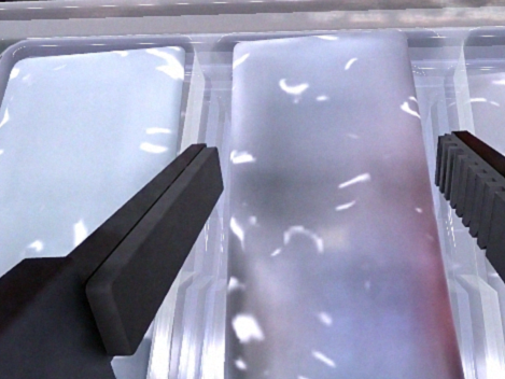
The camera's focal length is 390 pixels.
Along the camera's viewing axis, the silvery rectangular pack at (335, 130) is 11.6 centimeters out.
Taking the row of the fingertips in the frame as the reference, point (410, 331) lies below it.
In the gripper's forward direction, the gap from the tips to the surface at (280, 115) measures 2.7 centimeters.
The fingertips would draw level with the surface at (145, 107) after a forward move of 3.2 centimeters.
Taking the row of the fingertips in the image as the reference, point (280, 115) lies above it.
